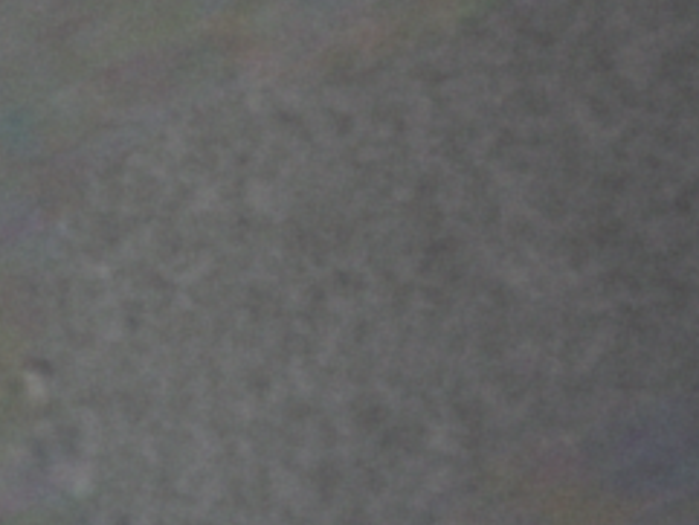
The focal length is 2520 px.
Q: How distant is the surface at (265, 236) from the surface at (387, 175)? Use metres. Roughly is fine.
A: 0.04 metres
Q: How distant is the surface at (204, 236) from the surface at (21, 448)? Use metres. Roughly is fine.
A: 0.09 metres
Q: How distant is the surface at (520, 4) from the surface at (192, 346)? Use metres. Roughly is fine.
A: 0.14 metres
